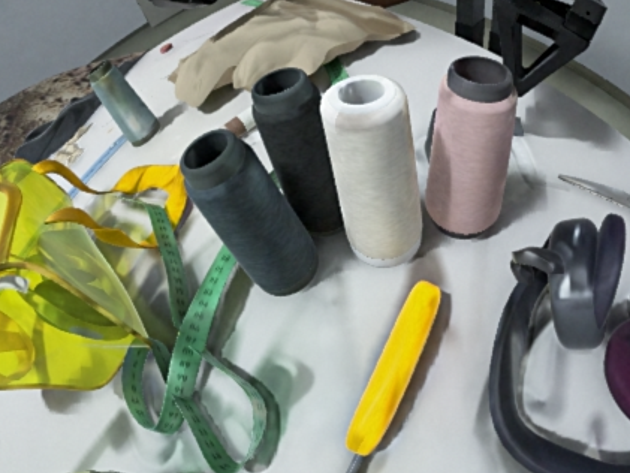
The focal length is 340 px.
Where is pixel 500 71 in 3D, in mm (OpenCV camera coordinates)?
(88, -85, 138)

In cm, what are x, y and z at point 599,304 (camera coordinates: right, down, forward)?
(13.1, 2.9, 11.7)

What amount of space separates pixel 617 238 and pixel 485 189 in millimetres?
79

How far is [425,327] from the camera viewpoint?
0.173 m

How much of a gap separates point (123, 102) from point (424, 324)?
405 mm

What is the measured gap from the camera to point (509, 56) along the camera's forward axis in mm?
193

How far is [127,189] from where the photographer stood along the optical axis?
34.8 centimetres

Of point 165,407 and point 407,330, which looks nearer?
point 407,330

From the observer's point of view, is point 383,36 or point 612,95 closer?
point 383,36

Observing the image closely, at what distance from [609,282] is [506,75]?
0.109 metres

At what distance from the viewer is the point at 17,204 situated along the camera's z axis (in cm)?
18.8

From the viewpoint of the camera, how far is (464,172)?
16.9 centimetres

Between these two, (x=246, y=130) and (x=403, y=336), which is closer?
(x=403, y=336)

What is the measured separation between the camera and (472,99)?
0.446ft

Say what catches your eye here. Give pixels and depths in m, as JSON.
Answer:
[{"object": "white thread cone", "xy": [376, 150], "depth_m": 0.143}, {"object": "yellow handled screwdriver", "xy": [385, 398], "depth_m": 0.158}, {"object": "clear yellow bag", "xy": [36, 252], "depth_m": 0.162}, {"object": "pale blue-green thread cone", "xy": [123, 95], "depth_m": 0.348}, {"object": "dark teal thread cone", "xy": [229, 166], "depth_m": 0.149}]

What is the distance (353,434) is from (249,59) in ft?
1.183

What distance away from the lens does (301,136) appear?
0.176m

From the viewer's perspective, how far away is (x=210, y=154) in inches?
6.63
